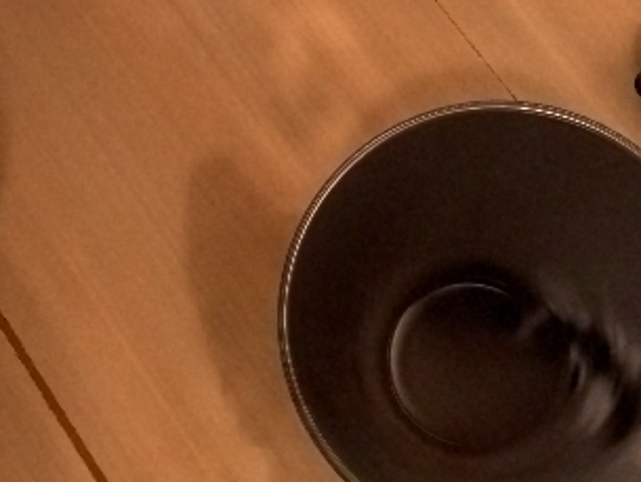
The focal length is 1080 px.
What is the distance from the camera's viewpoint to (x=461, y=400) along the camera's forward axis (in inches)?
10.80

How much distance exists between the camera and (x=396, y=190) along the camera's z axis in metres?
0.21

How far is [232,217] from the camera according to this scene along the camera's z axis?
0.958 ft

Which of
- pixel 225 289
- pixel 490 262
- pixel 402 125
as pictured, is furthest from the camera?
pixel 225 289

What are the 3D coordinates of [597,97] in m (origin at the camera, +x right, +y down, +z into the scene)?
(0.075, -0.039, 0.290)

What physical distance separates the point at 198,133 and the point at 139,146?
0.055ft

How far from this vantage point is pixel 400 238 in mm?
234

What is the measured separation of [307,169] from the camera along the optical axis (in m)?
0.29

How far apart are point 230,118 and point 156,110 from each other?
0.82 inches

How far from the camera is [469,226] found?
24.2cm

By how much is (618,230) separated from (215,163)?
126 millimetres

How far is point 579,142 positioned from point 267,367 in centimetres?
12.3

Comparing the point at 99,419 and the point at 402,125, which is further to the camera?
the point at 99,419

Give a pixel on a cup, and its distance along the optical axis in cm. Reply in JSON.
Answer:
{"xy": [429, 283], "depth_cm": 27.8}

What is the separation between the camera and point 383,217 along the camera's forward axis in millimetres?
216

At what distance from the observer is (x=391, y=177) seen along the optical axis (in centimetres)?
20.1

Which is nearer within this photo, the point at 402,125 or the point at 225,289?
the point at 402,125

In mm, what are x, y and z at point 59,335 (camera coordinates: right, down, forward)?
(-69, 25, 290)
